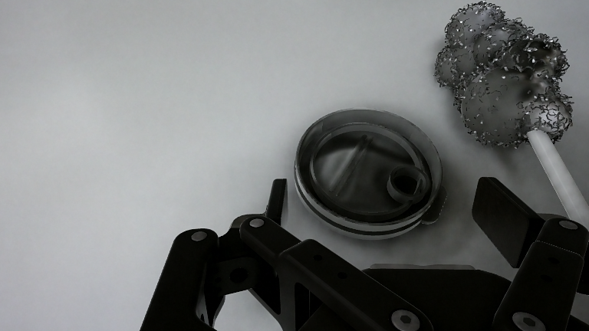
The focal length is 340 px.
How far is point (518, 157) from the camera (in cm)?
21.0
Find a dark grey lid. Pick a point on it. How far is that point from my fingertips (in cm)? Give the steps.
Where the fingertips would meet: pixel (375, 182), depth ≈ 17.0 cm
Dark grey lid: pixel (354, 169), depth ≈ 19.7 cm
Ahead = object depth − fingertip depth = 19.7 − 17.0 = 2.7 cm
Right of the fingertips ≈ -0.5 cm
Down from the fingertips ≈ -0.6 cm
Distance = √(ahead² + right² + down²) = √(2.7² + (-0.5)² + (-0.6)²) = 2.8 cm
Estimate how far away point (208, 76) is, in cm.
25.9
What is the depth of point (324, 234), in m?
0.183
